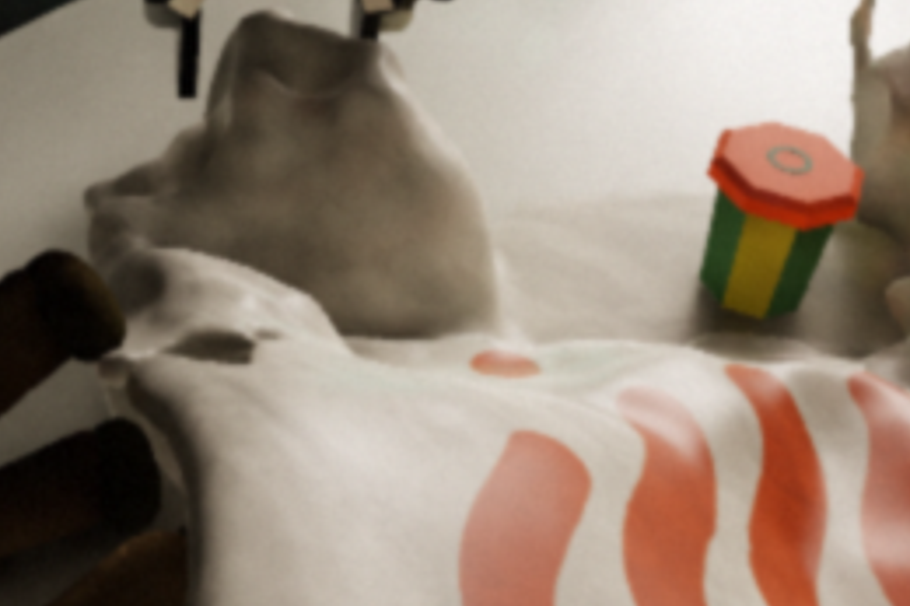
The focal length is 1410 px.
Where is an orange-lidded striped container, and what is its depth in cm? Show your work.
Pixel: (768, 260)
Opposite edges: (707, 244), (811, 276)
Size in pixels = √((811 − 707)² + (276 − 244)²) = 109 px
Real size ≈ 3.6 cm
Depth = focal length × real size ÷ size in pixels = 1410 × 3.6 ÷ 109 = 46.6 cm
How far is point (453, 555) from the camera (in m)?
0.278
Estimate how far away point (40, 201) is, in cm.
49.1
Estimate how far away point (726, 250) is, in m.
0.480
